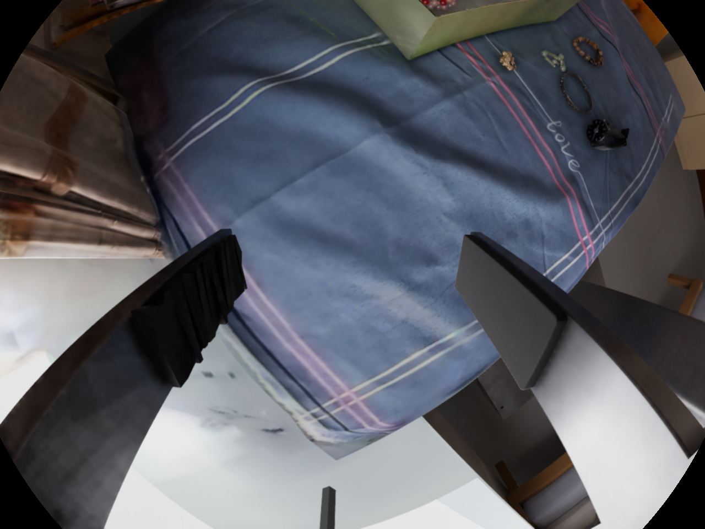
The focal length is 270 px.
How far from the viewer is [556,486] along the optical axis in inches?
30.90

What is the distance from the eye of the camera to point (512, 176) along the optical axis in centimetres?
22.7

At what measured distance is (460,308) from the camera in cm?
25.1

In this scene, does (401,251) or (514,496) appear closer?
(401,251)

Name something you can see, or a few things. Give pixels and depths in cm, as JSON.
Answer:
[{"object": "black wristwatch", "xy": [600, 126], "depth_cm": 19.7}]

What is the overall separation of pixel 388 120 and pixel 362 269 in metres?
0.136

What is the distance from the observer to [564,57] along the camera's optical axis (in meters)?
0.204

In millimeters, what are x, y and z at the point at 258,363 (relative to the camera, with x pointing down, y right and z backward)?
(99, -94, -247)

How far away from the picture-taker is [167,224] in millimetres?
232

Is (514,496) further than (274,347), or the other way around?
(514,496)

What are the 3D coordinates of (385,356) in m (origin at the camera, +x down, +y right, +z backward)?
(0.092, 0.033, -0.257)

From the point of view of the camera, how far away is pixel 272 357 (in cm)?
24.9

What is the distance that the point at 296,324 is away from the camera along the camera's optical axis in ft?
0.814

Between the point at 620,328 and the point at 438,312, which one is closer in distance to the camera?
the point at 438,312

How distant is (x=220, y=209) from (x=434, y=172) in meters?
0.199

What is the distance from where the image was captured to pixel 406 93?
21.8 cm

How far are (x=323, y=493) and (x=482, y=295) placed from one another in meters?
0.431

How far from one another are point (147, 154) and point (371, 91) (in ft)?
0.787
